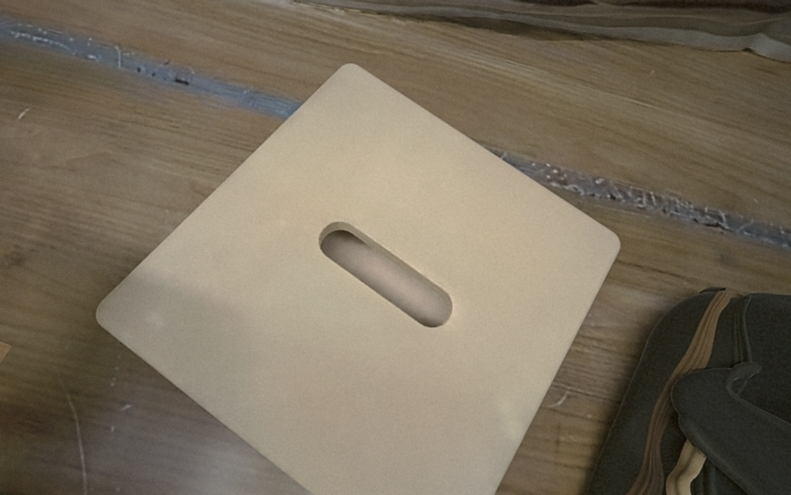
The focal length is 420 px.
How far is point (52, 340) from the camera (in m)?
0.242
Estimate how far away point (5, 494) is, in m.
0.215
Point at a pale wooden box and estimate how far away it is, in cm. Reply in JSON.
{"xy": [525, 258], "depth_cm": 17.2}
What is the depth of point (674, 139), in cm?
35.0
